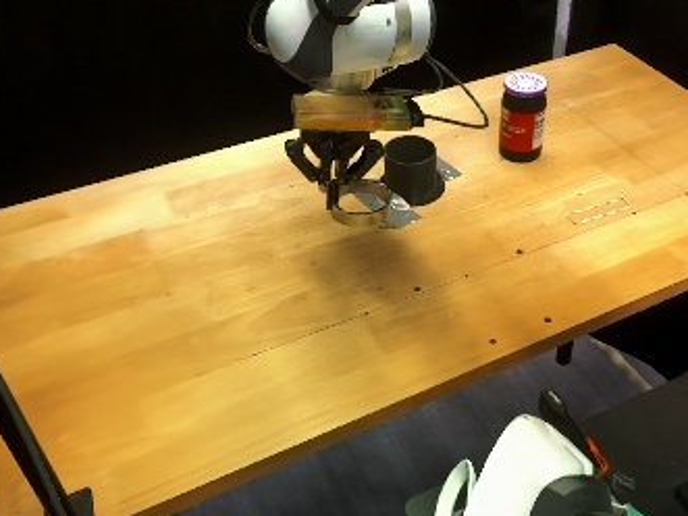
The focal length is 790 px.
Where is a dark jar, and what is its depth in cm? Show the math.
Pixel: (514, 111)
Edge pixels: (498, 127), (544, 129)
Size in the image = √((544 − 498)² + (129 − 127)²) = 46 px
Physical size ≈ 7.1 cm
Depth = focal length × physical size / size in the image = 790 × 7.1 / 46 = 121.9 cm
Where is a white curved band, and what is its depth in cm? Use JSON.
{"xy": [460, 471], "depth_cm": 80.5}
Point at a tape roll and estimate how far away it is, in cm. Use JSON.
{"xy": [377, 219], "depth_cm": 104.1}
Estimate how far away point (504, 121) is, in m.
1.230
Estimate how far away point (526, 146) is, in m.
1.239
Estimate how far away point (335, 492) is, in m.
1.767
